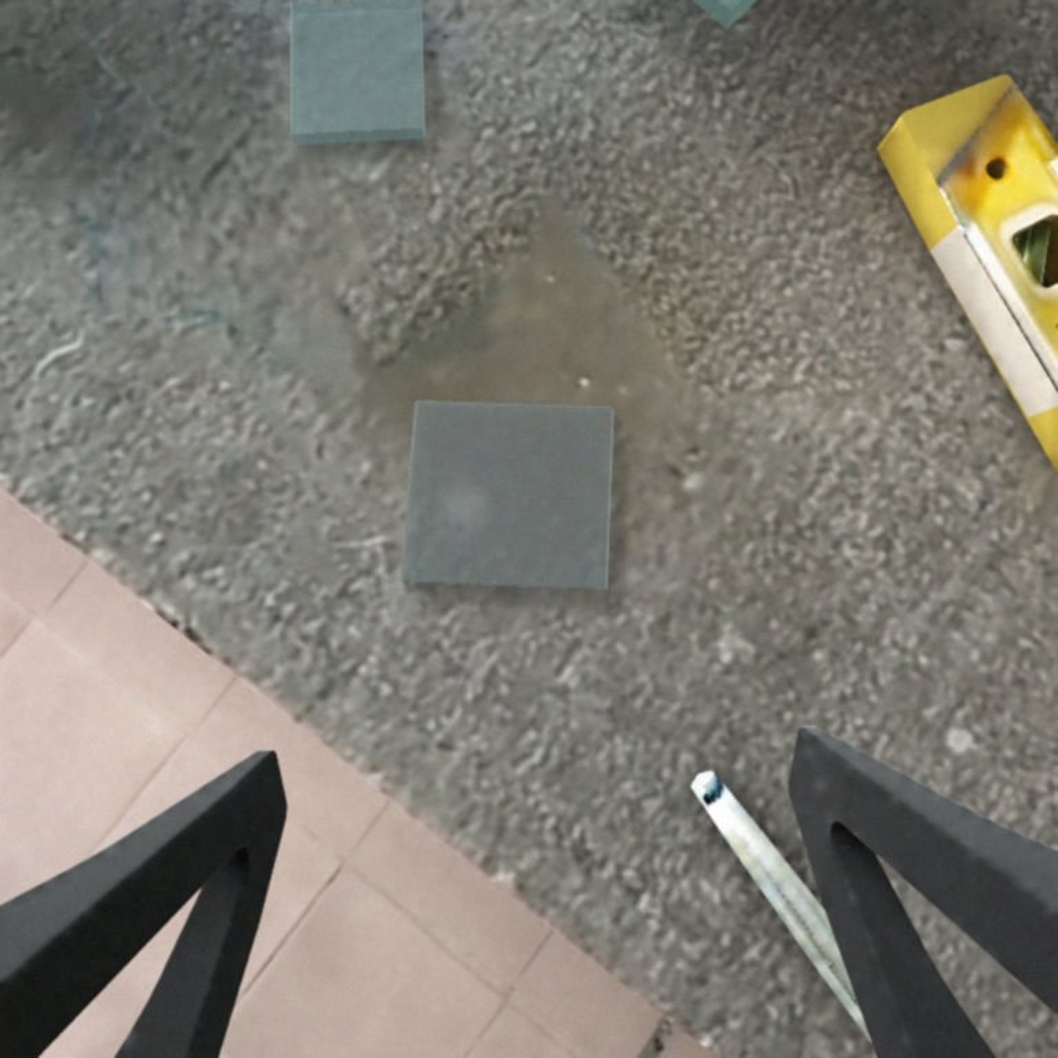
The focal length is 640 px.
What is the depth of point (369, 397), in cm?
22.2
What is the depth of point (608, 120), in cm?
23.1
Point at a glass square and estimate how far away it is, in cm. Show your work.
Position in the image: (528, 466)
Edge pixels: (408, 490), (610, 498)
Apparent span = √((610 − 408)² + (498 − 490)²) = 202 px
True span ≈ 6.7 cm
Distance from the camera = focal length × true span / apparent span = 640 × 6.7 / 202 = 21.2 cm
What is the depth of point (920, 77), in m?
0.231
